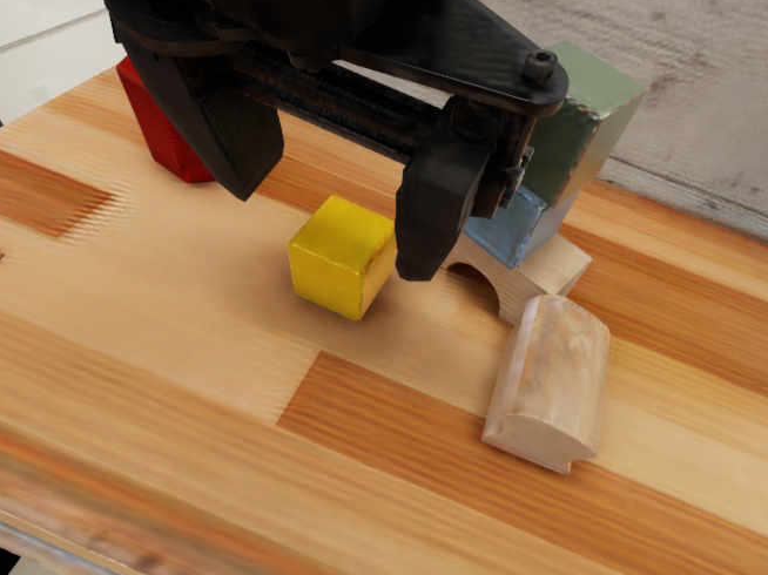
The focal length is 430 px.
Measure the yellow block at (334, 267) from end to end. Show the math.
Physical size ≈ 4.0 cm
Endpoints: (318, 303), (362, 207)
Size in the image = sqrt((362 - 318)^2 + (303 - 207)^2) = 106 px
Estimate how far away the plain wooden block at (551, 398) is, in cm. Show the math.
Physical size ≈ 5.6 cm
Endpoints: (534, 462), (578, 305)
Size in the image = sqrt((578 - 534)^2 + (462 - 305)^2) = 163 px
Depth = focal length * physical size / size in the image = 430 * 5.6 / 163 = 14.8 cm
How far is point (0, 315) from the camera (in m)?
0.14
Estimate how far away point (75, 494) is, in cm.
11.8
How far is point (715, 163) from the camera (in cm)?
21.9
